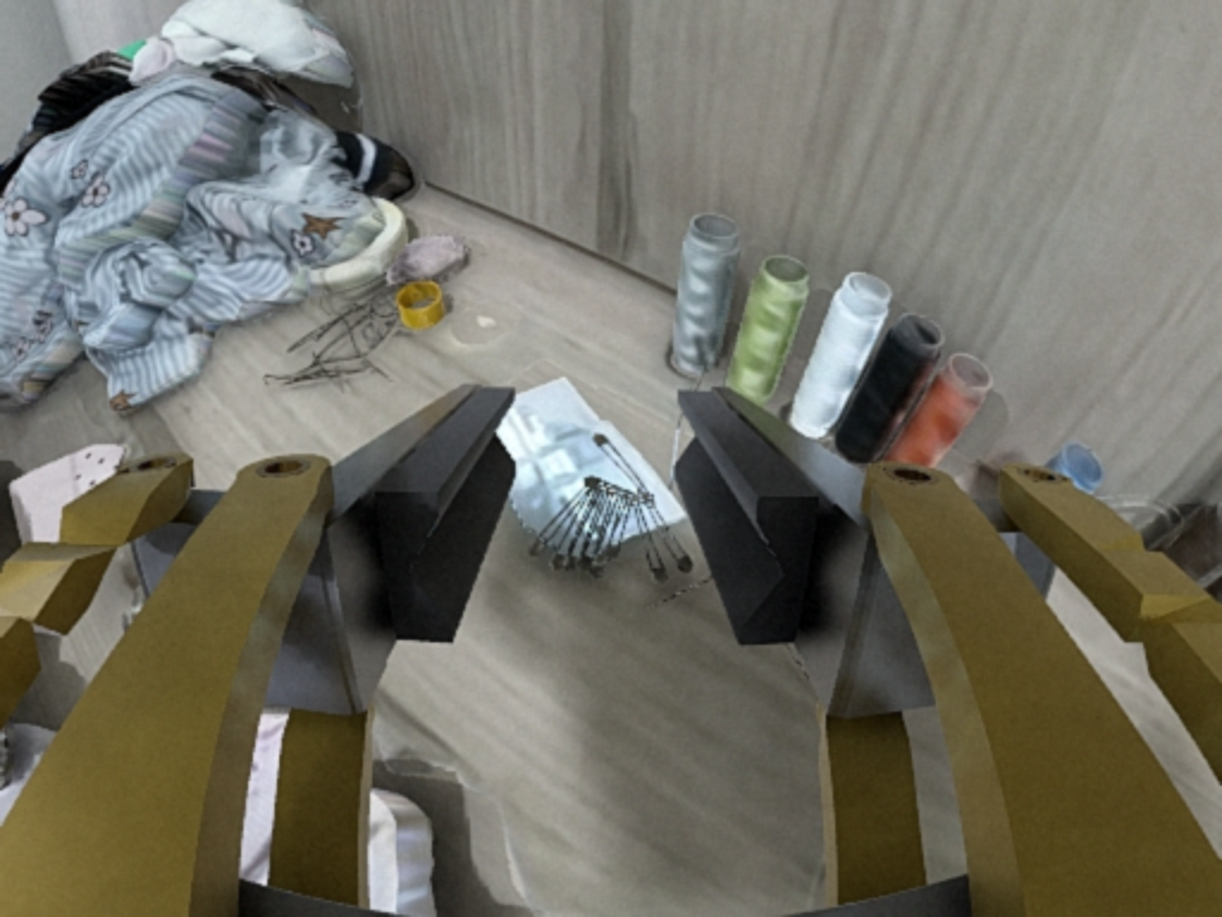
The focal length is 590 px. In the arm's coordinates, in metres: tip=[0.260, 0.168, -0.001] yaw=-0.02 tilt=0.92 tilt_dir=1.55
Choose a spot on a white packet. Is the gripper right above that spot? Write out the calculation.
White packet: at (545, 435)
Spot straight below the gripper: (593, 522)
Gap right in the picture ≈ -0.015 m
Gap up in the picture ≈ 0.032 m
Picture right, in the arm's axes = (cos(yaw), sin(yaw)) = (cos(-0.02), sin(-0.02)) = (1.000, -0.020)
Picture up, in the arm's axes = (-sin(yaw), cos(yaw)) = (0.020, 1.000)
Move = gap right × picture right + gap up × picture up = -0.015 × (1.000, -0.020) + 0.032 × (0.020, 1.000) = (-0.014, 0.032) m
Goal = tip + move = (0.260, 0.168) + (-0.014, 0.032) = (0.246, 0.200) m
Length of the move = √((-0.014)² + 0.032²) = 0.035 m
Lined up (within 0.02 m)? 0.035 ≥ 0.02, so no
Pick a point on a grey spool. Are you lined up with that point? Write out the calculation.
Grey spool: at (712, 275)
Spot straight below the gripper: (593, 522)
Gap right in the picture ≈ 0.034 m
Gap up in the picture ≈ 0.060 m
Picture right, in the arm's axes = (cos(yaw), sin(yaw)) = (cos(-0.02), sin(-0.02)) = (1.000, -0.020)
Picture up, in the arm's axes = (-sin(yaw), cos(yaw)) = (0.020, 1.000)
Move = gap right × picture right + gap up × picture up = 0.034 × (1.000, -0.020) + 0.060 × (0.020, 1.000) = (0.035, 0.059) m
Goal = tip + move = (0.260, 0.168) + (0.035, 0.059) = (0.295, 0.227) m
Length of the move = √(0.035² + 0.059²) = 0.069 m
Lined up (within 0.02 m)? 0.069 ≥ 0.02, so no
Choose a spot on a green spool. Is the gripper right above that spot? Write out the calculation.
Green spool: at (774, 294)
Spot straight below the gripper: (593, 522)
Gap right in the picture ≈ 0.049 m
Gap up in the picture ≈ 0.045 m
Picture right, in the arm's axes = (cos(yaw), sin(yaw)) = (cos(-0.02), sin(-0.02)) = (1.000, -0.020)
Picture up, in the arm's axes = (-sin(yaw), cos(yaw)) = (0.020, 1.000)
Move = gap right × picture right + gap up × picture up = 0.049 × (1.000, -0.020) + 0.045 × (0.020, 1.000) = (0.050, 0.044) m
Goal = tip + move = (0.260, 0.168) + (0.050, 0.044) = (0.310, 0.212) m
Length of the move = √(0.050² + 0.044²) = 0.067 m
Lined up (within 0.02 m)? 0.067 ≥ 0.02, so no
